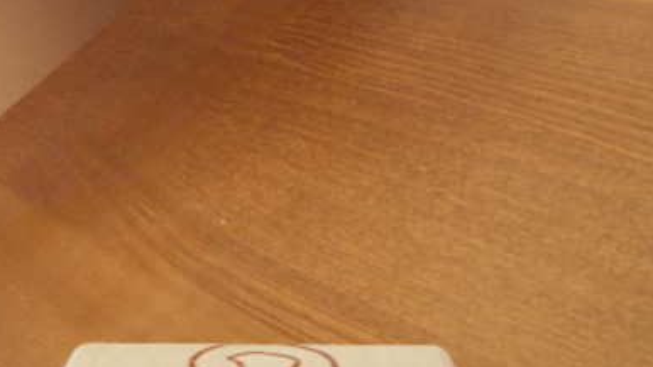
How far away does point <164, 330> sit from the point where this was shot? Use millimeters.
649 mm.
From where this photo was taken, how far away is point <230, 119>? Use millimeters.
795 mm.
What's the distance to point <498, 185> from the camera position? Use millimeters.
618 mm.
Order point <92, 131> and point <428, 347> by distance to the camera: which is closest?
Point <428, 347>.
